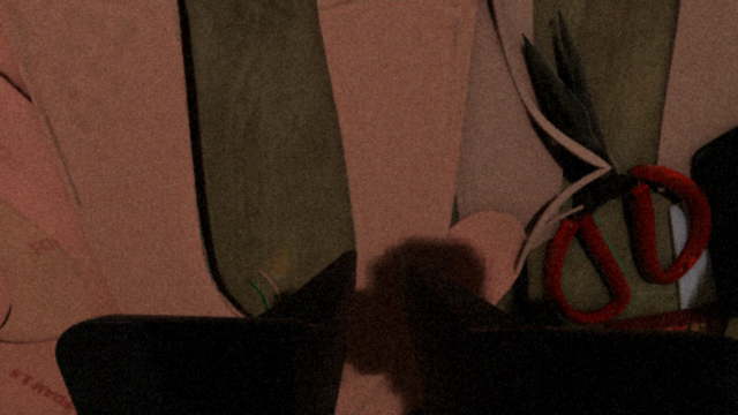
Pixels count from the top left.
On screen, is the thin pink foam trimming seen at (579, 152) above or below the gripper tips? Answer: above
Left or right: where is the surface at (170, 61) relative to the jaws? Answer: left
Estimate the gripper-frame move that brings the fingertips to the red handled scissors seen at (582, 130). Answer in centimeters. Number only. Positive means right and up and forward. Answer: [12.2, 4.9, 6.4]
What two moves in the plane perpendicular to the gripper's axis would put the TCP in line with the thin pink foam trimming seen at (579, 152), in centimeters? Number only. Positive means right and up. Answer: [11.5, 3.8]
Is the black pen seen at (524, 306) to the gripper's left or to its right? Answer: right
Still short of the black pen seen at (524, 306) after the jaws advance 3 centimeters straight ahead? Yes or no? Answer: yes
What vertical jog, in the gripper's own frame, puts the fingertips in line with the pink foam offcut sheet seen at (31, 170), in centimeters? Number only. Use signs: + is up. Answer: 3.1
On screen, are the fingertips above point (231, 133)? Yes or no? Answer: no
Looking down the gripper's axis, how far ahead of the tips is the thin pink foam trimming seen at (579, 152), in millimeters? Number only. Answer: 54
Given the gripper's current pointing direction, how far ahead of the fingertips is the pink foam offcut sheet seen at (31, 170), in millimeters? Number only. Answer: 44
